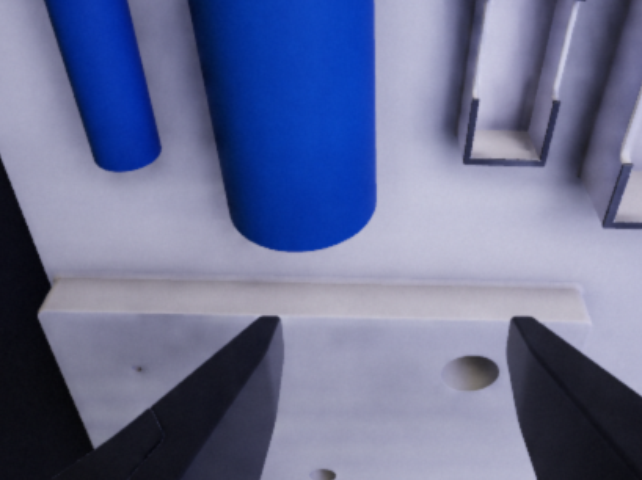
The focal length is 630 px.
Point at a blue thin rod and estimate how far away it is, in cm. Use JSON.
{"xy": [101, 76], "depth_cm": 12.4}
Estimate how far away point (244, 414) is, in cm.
9.5
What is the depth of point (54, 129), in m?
0.149
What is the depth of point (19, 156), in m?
0.153
